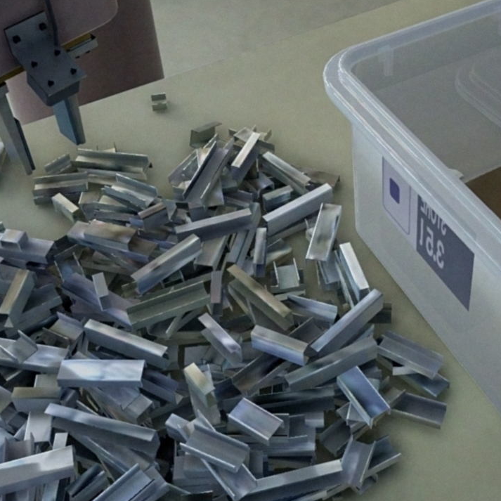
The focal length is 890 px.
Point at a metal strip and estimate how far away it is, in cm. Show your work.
Pixel: (100, 372)
Edges: (58, 373), (141, 373)
Apparent size = 141 - 58 = 83 px
Physical size ≈ 4.2 cm
Distance = focal length * physical size / apparent size = 890 * 4.2 / 83 = 45.0 cm
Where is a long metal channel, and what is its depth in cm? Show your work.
Pixel: (92, 159)
Edges: (77, 158), (148, 165)
Apparent size = sqrt((148 - 77)^2 + (165 - 158)^2) = 71 px
Physical size ≈ 5.0 cm
Distance = focal length * physical size / apparent size = 890 * 5.0 / 71 = 62.7 cm
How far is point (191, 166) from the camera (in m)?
0.589
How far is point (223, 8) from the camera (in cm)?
216.9
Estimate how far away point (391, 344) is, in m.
0.491
